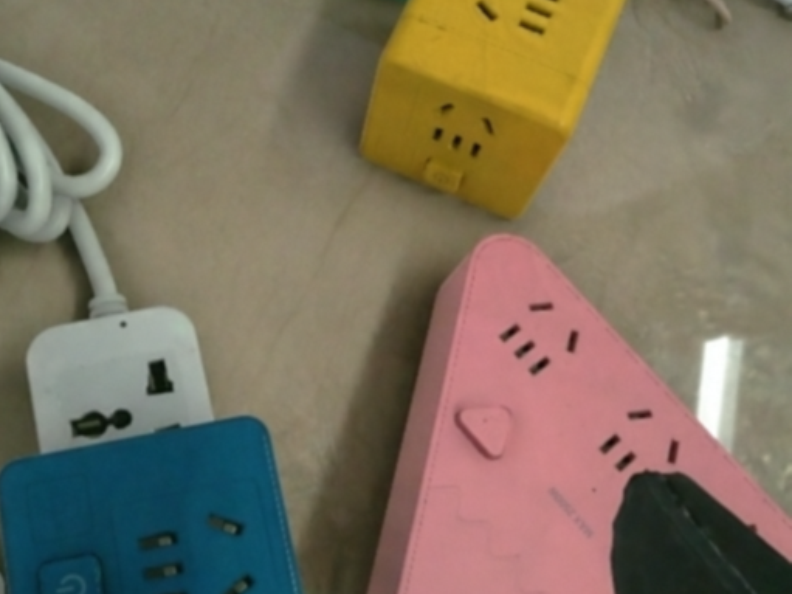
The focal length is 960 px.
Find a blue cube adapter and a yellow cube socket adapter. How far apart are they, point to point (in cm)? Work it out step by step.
Blue cube adapter: pixel (120, 587), depth ≈ 19.9 cm
Yellow cube socket adapter: pixel (516, 28), depth ≈ 28.1 cm
Difference in the image plane ≈ 17.6 cm
Depth difference = 28.1 − 19.9 = 8.2 cm
Total distance = √(difference in the image plane² + depth difference²) = √(17.6² + 8.2²) = 19.4 cm
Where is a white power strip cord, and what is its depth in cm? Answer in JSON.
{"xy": [92, 258], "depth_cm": 30.3}
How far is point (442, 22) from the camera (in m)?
0.280
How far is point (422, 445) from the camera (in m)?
0.267
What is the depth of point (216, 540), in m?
0.203
